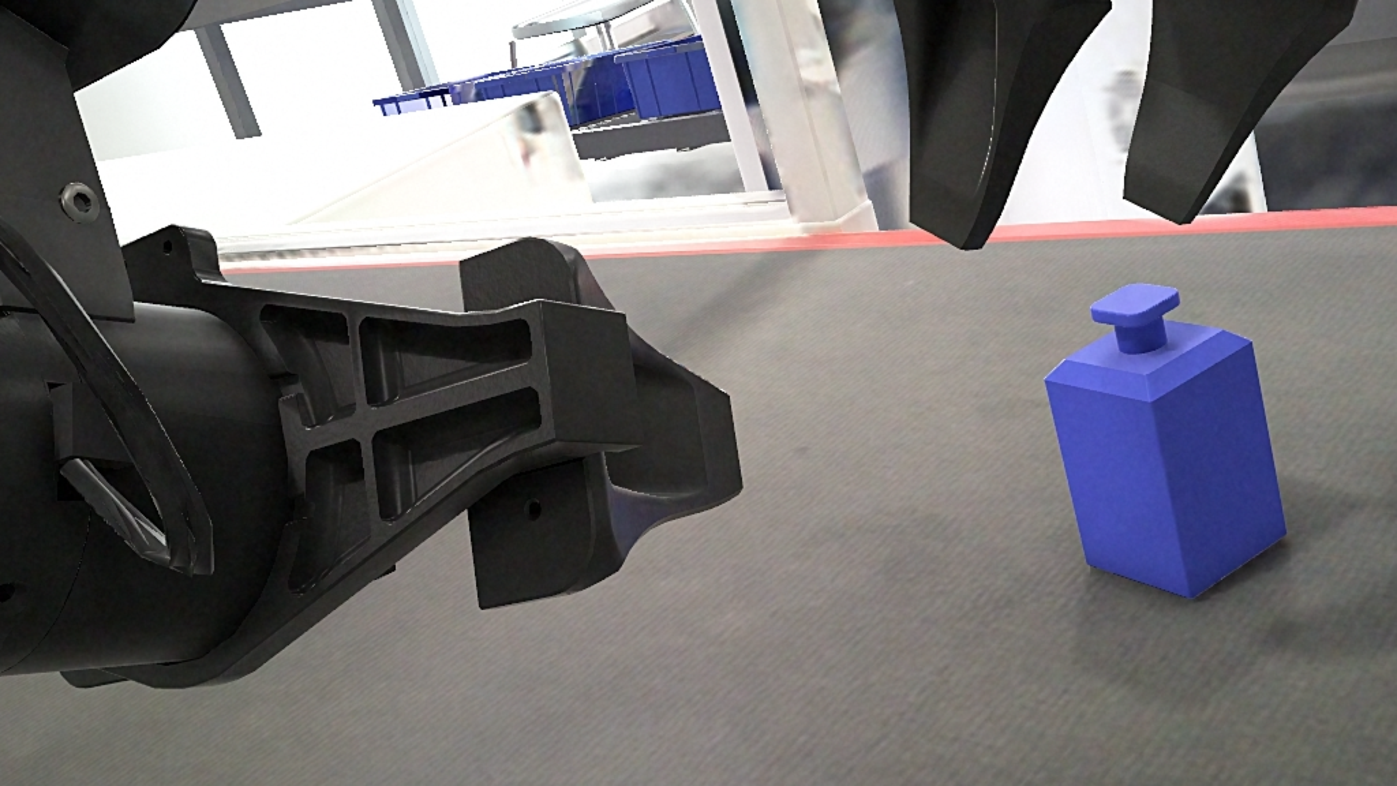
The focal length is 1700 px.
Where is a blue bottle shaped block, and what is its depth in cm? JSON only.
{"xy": [1180, 494], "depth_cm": 51.3}
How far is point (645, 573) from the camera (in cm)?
65.2
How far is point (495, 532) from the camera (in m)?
0.261
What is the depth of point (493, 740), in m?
0.568
